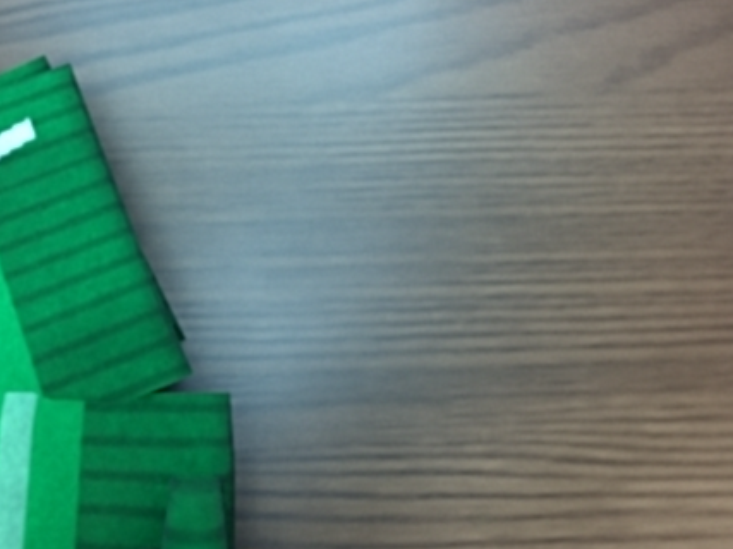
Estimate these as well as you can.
Prompt: Seen from the camera, which is farther off, the surface at column 35, row 74 or the surface at column 488, row 201?
Response: The surface at column 488, row 201.

Prompt: Is the camera closer to the surface at column 66, row 352 than to the surface at column 589, row 69?
Response: Yep.

Prompt: In this photo, does the surface at column 690, row 481 lie less than 0.3 metres from the point the shot was taken from?
Response: Yep.

